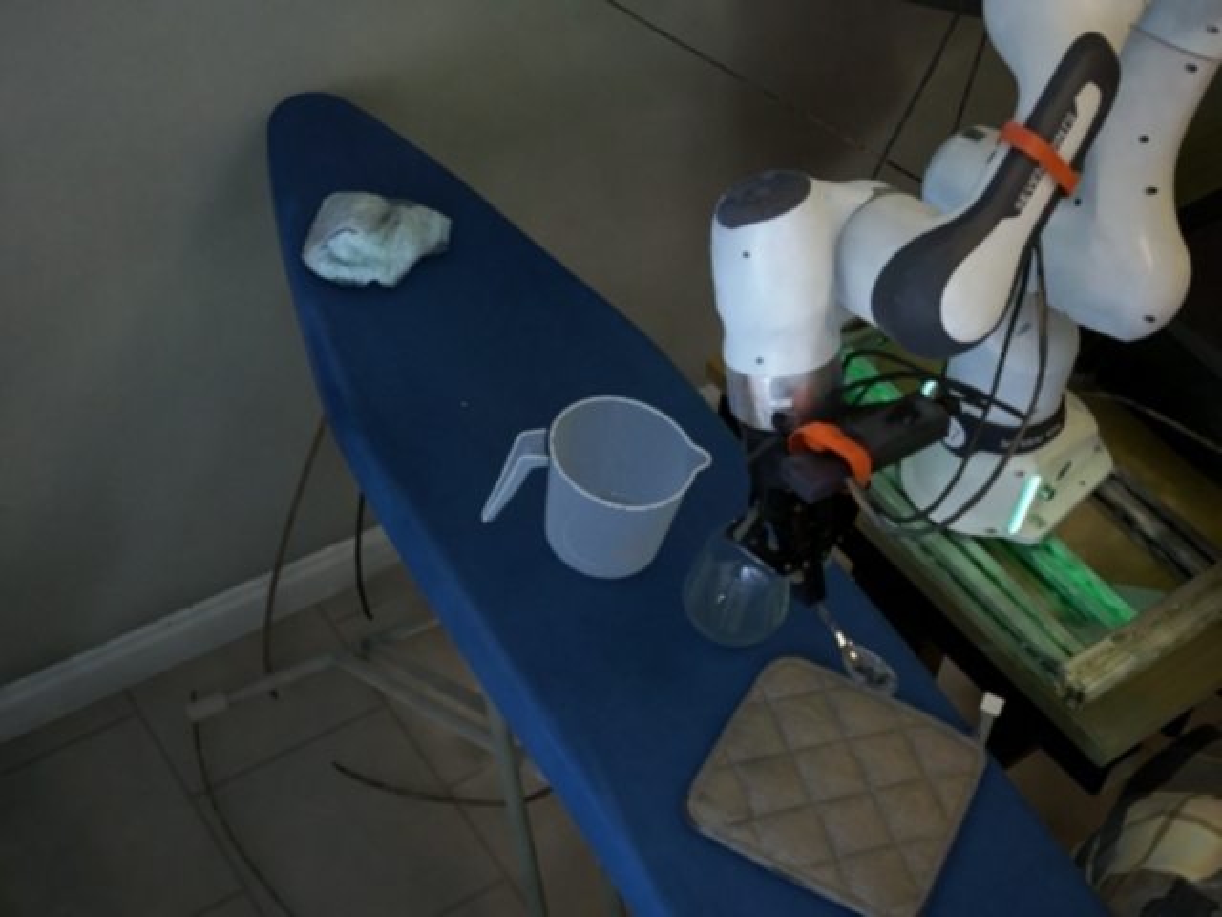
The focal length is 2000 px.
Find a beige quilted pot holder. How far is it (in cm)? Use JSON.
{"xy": [846, 830], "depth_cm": 165.2}
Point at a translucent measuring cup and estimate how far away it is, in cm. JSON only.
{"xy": [617, 486], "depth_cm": 186.7}
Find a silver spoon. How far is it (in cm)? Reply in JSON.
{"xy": [886, 684], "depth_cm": 157.8}
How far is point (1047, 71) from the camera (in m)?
1.416
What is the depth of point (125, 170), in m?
2.156
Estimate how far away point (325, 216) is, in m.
2.063
